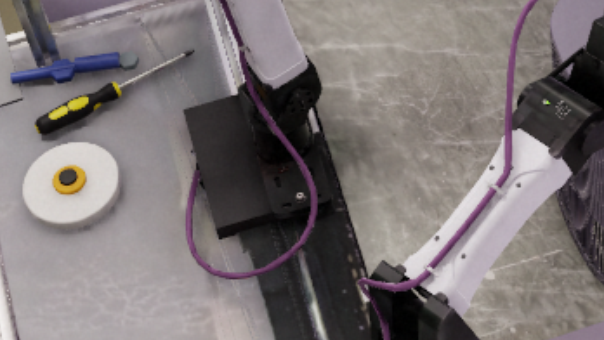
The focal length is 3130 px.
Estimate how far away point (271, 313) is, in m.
3.515
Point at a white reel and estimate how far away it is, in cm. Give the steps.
Position in the image: (89, 179)
Edges: (27, 208), (115, 164)
Span in the image = √((115 - 27)² + (208 - 164)²) = 98 px
Real span ≈ 11.4 cm
Depth = focal length · real span / span in the image = 3130 · 11.4 / 98 = 364.1 cm
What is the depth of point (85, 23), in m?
3.814
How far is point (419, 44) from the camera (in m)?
3.719
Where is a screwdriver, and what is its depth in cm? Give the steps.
Position in the image: (82, 108)
Edges: (36, 129), (194, 50)
Span in the image = √((194 - 36)² + (129 - 50)²) = 177 px
Real span ≈ 20.9 cm
Depth = focal length · real span / span in the image = 3130 · 20.9 / 177 = 369.6 cm
